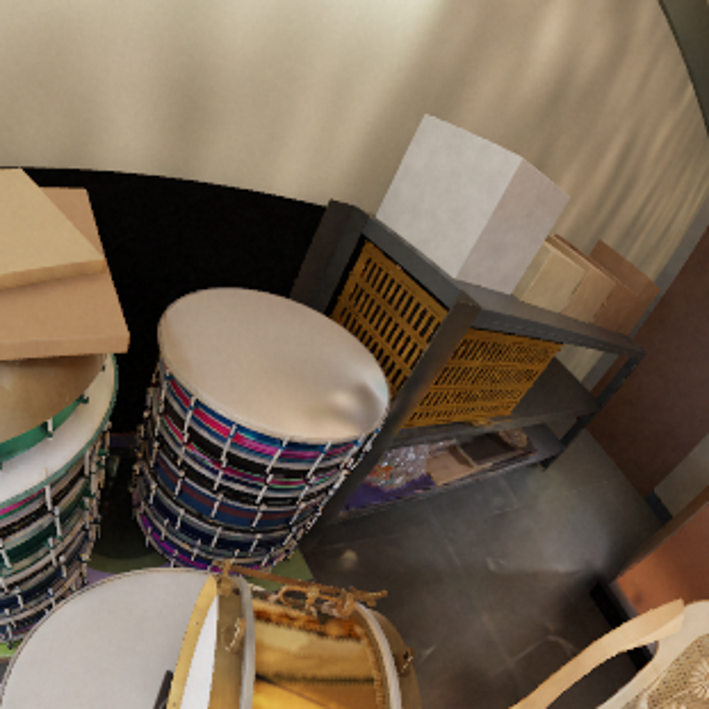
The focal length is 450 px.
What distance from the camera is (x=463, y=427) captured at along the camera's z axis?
1197mm

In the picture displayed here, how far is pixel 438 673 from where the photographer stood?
1.048 m

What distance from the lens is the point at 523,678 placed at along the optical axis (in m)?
1.139

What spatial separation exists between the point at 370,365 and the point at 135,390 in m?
0.634

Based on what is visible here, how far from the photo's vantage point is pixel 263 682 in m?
0.210

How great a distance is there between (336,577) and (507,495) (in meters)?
1.071

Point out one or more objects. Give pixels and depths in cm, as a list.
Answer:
- striped drum (235,509): 78.7 cm

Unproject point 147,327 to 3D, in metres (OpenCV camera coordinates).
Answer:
(-0.498, -0.079, 1.001)

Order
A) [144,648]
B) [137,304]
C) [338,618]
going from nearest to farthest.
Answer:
1. [338,618]
2. [144,648]
3. [137,304]

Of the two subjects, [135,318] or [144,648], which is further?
[135,318]

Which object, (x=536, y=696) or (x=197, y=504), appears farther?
(x=197, y=504)

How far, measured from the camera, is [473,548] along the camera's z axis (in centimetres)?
154.7

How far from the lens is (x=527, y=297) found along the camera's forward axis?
109.9cm

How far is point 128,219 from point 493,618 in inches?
63.01

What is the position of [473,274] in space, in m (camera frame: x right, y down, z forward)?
(0.259, -0.178, 0.946)

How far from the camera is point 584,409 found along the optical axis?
1874mm

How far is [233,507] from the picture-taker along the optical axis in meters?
0.783

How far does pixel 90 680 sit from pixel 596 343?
5.116 feet
